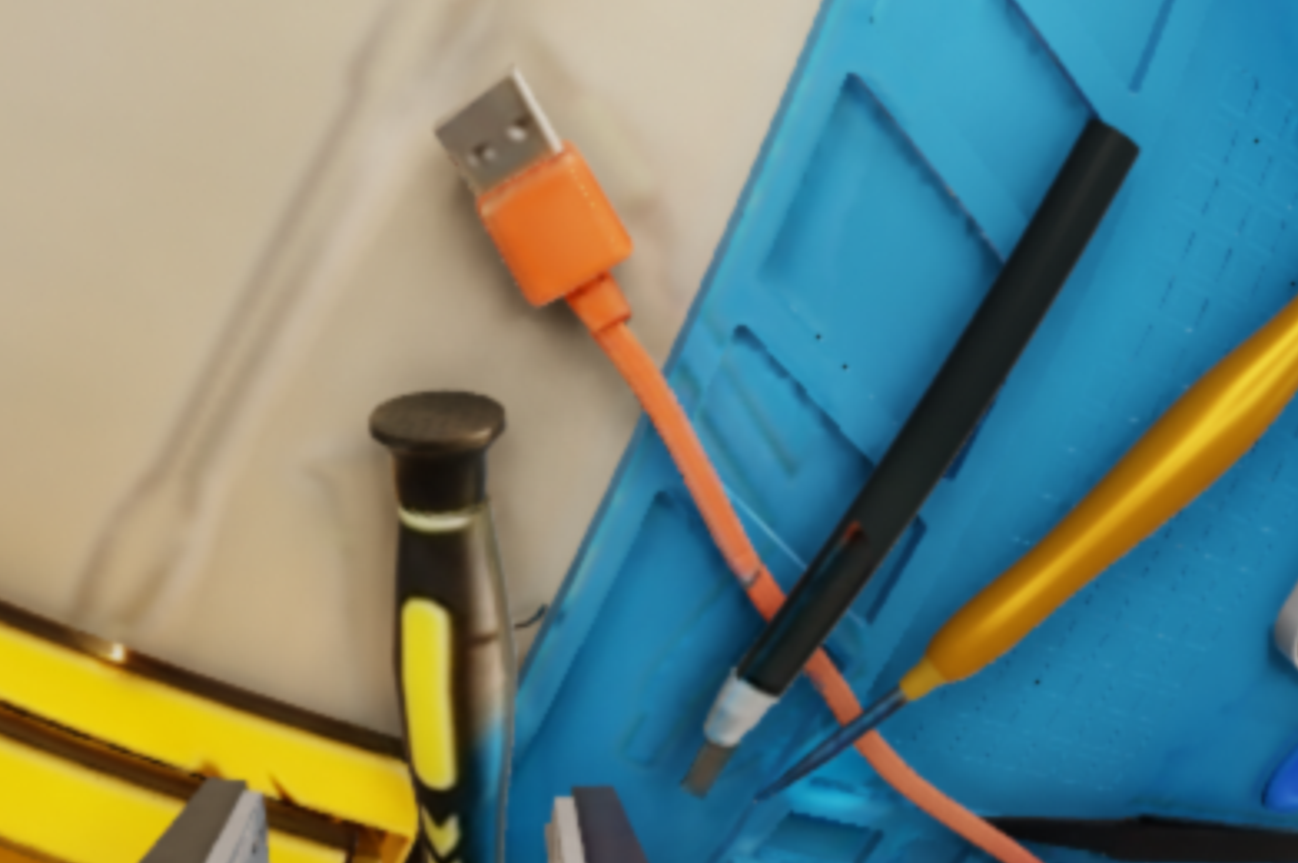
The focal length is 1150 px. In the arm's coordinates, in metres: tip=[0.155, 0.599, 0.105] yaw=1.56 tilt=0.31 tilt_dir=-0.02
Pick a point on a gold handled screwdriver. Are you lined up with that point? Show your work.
Gold handled screwdriver: pixel (1183, 433)
Where the gripper would land: (425, 670)
Gap right in the image ≈ 0.110 m
Gap up in the image ≈ 0.029 m
Image right, in the arm's axes = (cos(yaw), sin(yaw)) = (cos(1.56), sin(1.56)) = (0.011, 1.000)
Image up, in the arm's axes = (-sin(yaw), cos(yaw)) = (-1.000, 0.011)
Move = gap right * image right + gap up * image up = 0.110 * (0.011, 1.000) + 0.029 * (-1.000, 0.011) = (-0.028, 0.110) m
Goal = tip + move = (0.155, 0.599) + (-0.028, 0.110) = (0.127, 0.709) m
Distance to move = sqrt((-0.028)^2 + 0.110^2) = 0.114 m
Lined up (within 0.02 m)? 0.114 >= 0.02, so no
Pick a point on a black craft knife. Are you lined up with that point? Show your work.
Black craft knife: pixel (977, 373)
Where the gripper would land: (425, 670)
Gap right in the image ≈ 0.073 m
Gap up in the image ≈ 0.040 m
Image right, in the arm's axes = (cos(yaw), sin(yaw)) = (cos(1.56), sin(1.56)) = (0.011, 1.000)
Image up, in the arm's axes = (-sin(yaw), cos(yaw)) = (-1.000, 0.011)
Move = gap right * image right + gap up * image up = 0.073 * (0.011, 1.000) + 0.040 * (-1.000, 0.011) = (-0.039, 0.073) m
Goal = tip + move = (0.155, 0.599) + (-0.039, 0.073) = (0.116, 0.672) m
Distance to move = sqrt((-0.039)^2 + 0.073^2) = 0.083 m
Lined up (within 0.02 m)? 0.083 >= 0.02, so no
